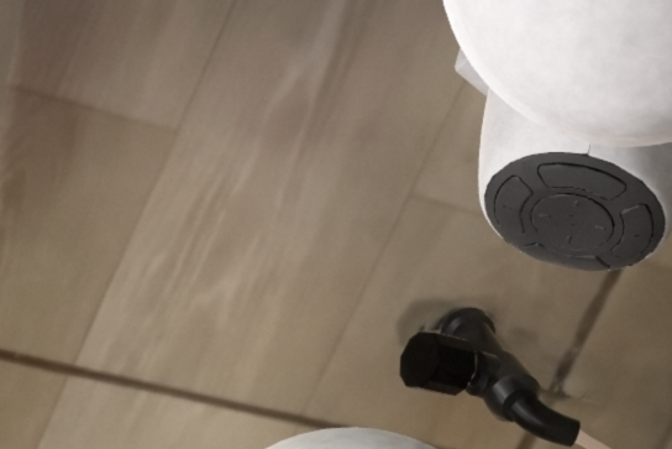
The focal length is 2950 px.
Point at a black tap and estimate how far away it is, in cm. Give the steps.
Position in the image: (507, 374)
Edge pixels: (484, 403), (525, 367)
Span in pixels = √((525 − 484)² + (403 − 367)²) = 55 px
Actual span ≈ 2.7 cm
Depth = focal length × actual span ÷ span in pixels = 2950 × 2.7 ÷ 55 = 144.8 cm
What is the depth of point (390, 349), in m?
1.507
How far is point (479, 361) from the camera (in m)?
1.465
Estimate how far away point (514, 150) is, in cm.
109.6
